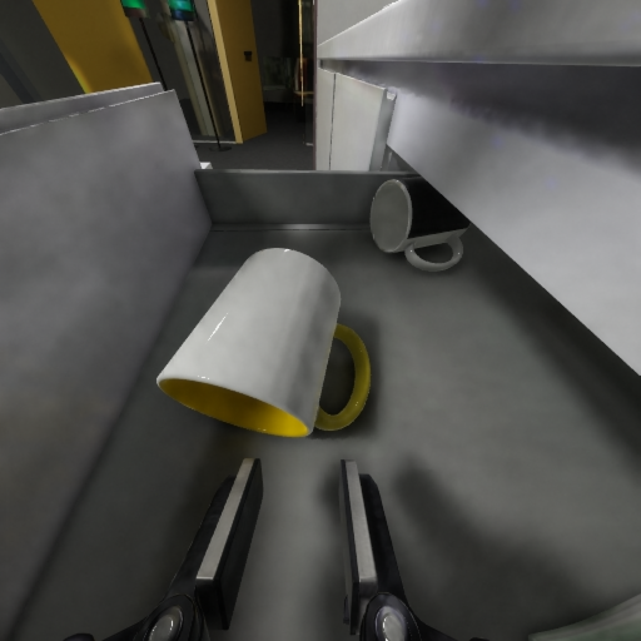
Checking: how far is the spot at (496, 417) from my camera right now, in metres? Digits only.
0.153
Estimate the depth separation of the cupboard door at (361, 140) relative to the white mug at (277, 387). [metres] Digits only.
0.255
the camera and the spot at (373, 495) less than 0.14 metres apart?
yes
the black mug at (416, 207) vs the spot at (346, 8), which is further away
spot at (346, 8)
